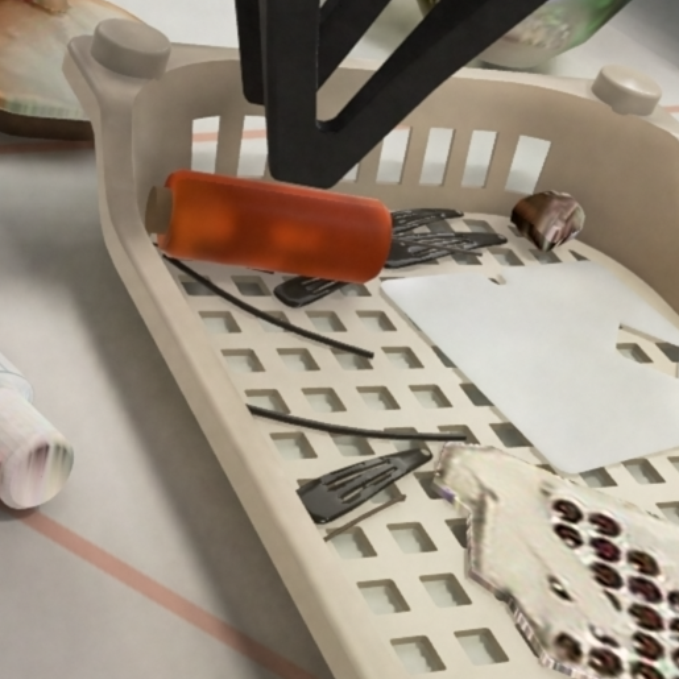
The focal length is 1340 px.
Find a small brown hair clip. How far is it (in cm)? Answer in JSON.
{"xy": [553, 222], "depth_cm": 36.2}
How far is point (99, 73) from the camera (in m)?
0.307
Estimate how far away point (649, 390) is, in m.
0.327
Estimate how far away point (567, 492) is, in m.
0.287
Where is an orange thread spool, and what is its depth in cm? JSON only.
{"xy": [301, 234], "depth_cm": 31.1}
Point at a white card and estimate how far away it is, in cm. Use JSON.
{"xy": [529, 373], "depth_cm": 32.0}
